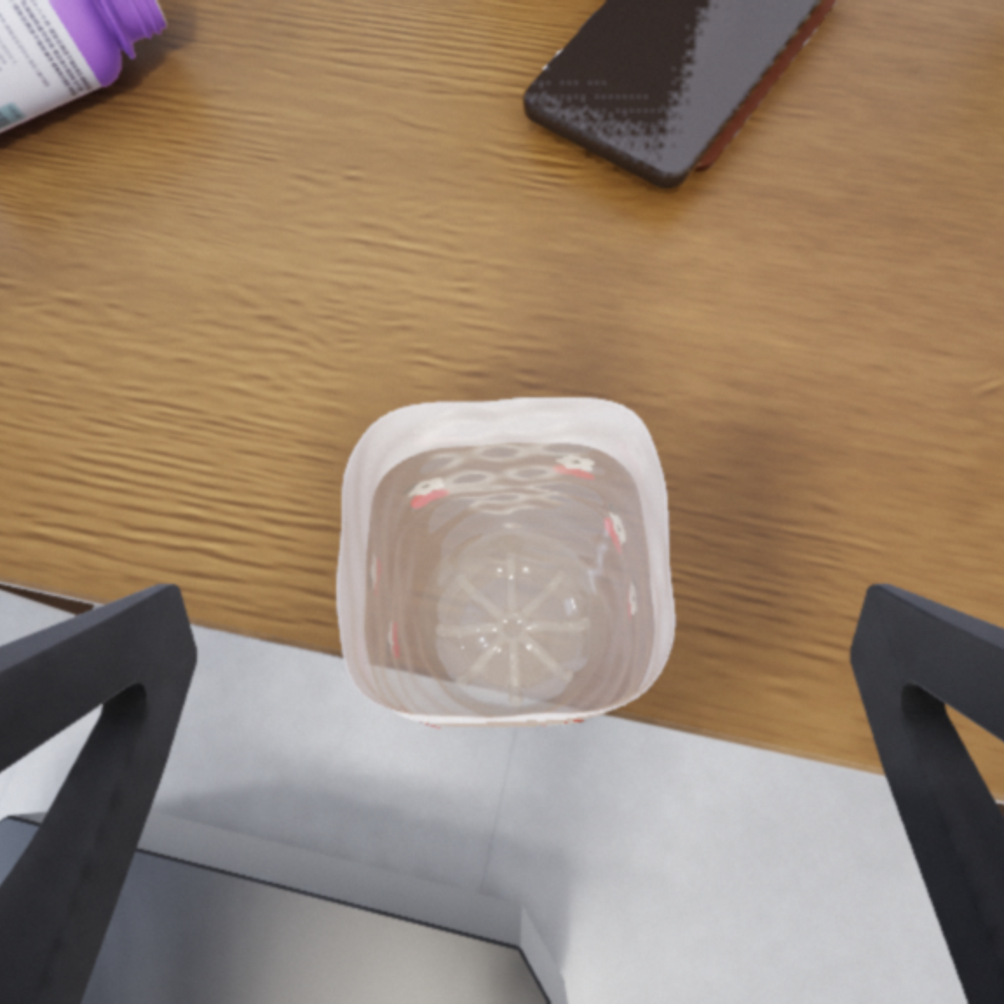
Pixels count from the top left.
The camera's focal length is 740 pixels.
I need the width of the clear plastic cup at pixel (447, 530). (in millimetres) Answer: approximately 68 mm
